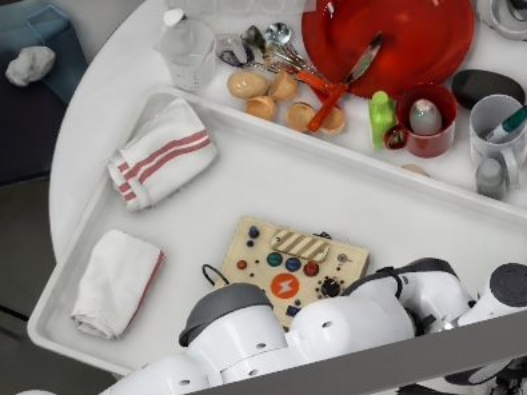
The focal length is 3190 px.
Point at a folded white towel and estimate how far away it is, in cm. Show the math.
Location: (114, 264)
Endpoints: (89, 333), (136, 237)
Apparent span = √((136 − 89)² + (333 − 237)²) = 107 px
Physical span ≈ 15.3 cm
Distance from the camera = focal length × physical span ÷ apparent span = 3190 × 15.3 ÷ 107 = 456.1 cm
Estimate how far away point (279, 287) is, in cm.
455.8
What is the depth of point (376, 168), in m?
4.645
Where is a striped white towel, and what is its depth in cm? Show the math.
Location: (159, 143)
Endpoints: (116, 189), (202, 124)
Apparent span = √((202 − 116)² + (189 − 124)²) = 108 px
Physical span ≈ 15.9 cm
Distance from the camera = focal length × physical span ÷ apparent span = 3190 × 15.9 ÷ 108 = 469.6 cm
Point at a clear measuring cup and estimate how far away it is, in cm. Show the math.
Location: (183, 48)
Endpoints: (168, 67), (225, 33)
Apparent span = √((225 − 168)² + (67 − 33)²) = 66 px
Physical span ≈ 9.8 cm
Distance from the camera = focal length × physical span ÷ apparent span = 3190 × 9.8 ÷ 66 = 473.7 cm
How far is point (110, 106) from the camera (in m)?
4.740
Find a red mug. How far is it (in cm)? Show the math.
Location: (427, 91)
Endpoints: (414, 155), (431, 82)
Apparent span = √((431 − 414)² + (155 − 82)²) = 75 px
Physical span ≈ 11.1 cm
Distance from the camera = focal length × physical span ÷ apparent span = 3190 × 11.1 ÷ 75 = 472.1 cm
